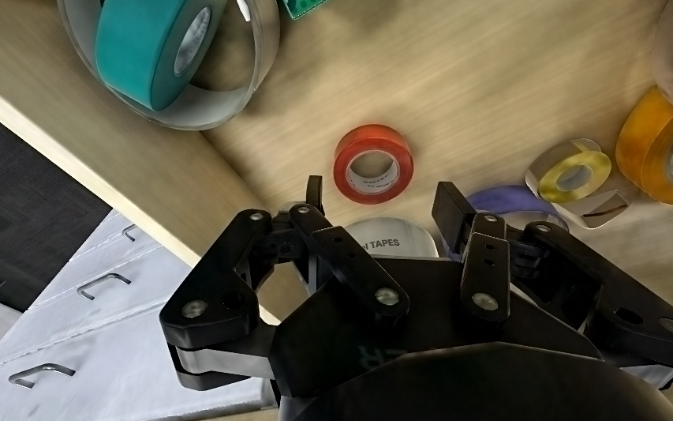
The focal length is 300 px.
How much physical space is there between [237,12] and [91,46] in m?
0.071

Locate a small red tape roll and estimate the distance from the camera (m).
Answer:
(362, 137), 0.188 m

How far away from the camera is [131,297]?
17.98 inches

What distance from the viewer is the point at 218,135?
208 millimetres

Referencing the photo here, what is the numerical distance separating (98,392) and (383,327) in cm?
42.1

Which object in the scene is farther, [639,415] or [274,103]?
[274,103]

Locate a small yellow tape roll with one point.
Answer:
(567, 171)

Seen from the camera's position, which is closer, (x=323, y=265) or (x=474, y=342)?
(x=474, y=342)

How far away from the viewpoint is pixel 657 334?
0.078 m

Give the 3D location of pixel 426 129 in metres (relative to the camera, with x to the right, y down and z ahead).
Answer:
(0.059, -0.053, 0.204)

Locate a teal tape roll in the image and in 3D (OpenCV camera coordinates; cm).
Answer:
(147,36), at (-6.6, -6.1, 10.5)

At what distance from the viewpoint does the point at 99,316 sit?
467mm

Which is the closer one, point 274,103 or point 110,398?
point 274,103

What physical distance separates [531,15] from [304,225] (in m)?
0.163

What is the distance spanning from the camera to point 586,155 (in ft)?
0.652

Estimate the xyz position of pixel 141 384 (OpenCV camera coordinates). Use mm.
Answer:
(-202, 180, 307)

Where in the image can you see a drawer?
[96,260]

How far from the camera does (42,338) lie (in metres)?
0.521

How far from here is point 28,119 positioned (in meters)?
0.116

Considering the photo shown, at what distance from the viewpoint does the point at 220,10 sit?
6.04 inches

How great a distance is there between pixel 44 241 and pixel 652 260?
193.1cm
